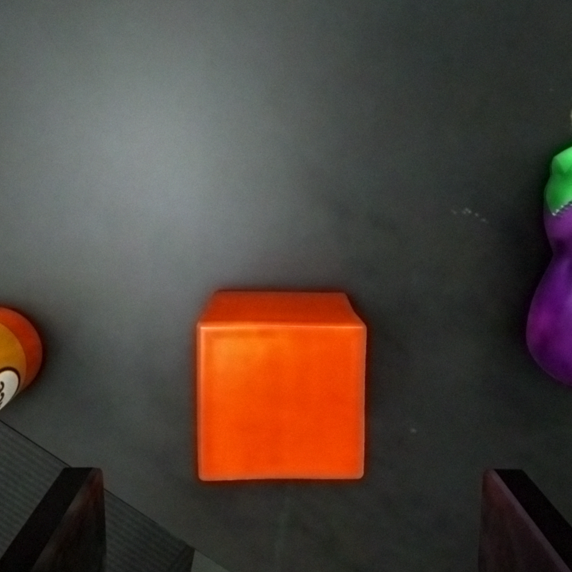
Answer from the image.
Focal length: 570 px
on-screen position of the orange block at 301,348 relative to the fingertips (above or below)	Above
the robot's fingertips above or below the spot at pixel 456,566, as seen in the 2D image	Above
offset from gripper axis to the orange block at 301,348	Right by 0.2 inches, then up by 0.6 inches
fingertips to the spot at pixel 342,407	1.9 inches
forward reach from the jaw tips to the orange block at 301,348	1.8 inches
